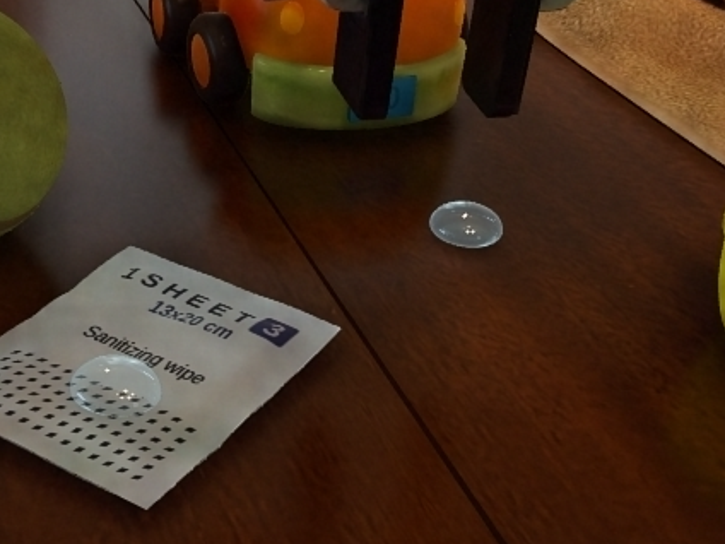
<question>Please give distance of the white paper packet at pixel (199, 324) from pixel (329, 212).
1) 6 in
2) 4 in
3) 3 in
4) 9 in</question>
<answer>3) 3 in</answer>
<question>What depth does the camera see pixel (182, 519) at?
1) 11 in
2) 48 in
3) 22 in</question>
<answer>1) 11 in</answer>
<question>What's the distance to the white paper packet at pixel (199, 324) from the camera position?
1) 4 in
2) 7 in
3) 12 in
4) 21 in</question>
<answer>3) 12 in</answer>
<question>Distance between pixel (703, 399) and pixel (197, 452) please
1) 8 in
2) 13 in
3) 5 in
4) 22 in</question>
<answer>3) 5 in</answer>
